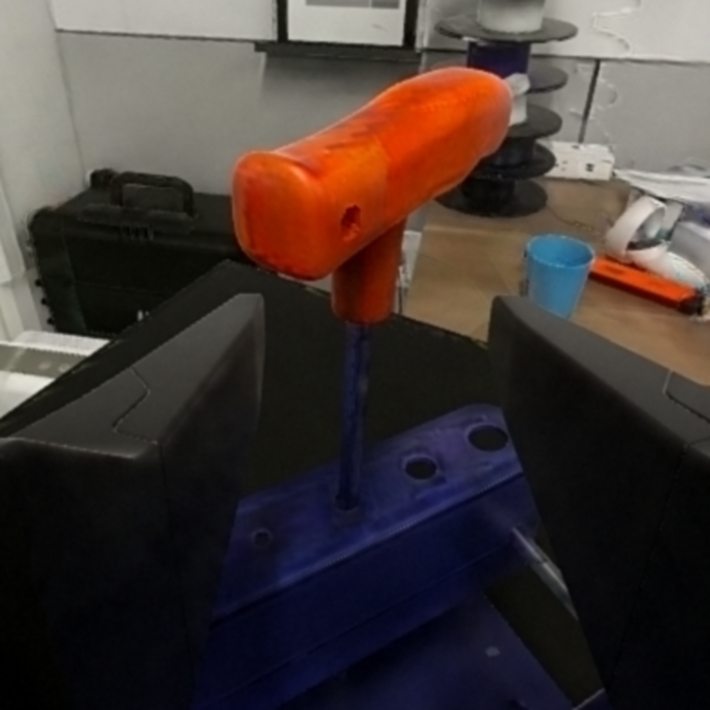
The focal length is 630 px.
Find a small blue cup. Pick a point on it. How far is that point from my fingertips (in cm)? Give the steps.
Where the fingertips would meet: pixel (377, 323), depth: about 11.1 cm
Small blue cup: pixel (543, 283), depth: about 74.4 cm
Forward = object depth - fingertip depth = 74.4 - 11.1 = 63.3 cm
Right of the fingertips: about 25.2 cm
Down from the fingertips: about -0.1 cm
Distance = sqrt(forward^2 + right^2 + down^2) = sqrt(63.3^2 + 25.2^2 + (-0.1)^2) = 68.1 cm
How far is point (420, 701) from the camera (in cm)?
18.6
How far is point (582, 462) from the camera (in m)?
0.08
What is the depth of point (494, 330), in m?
0.11
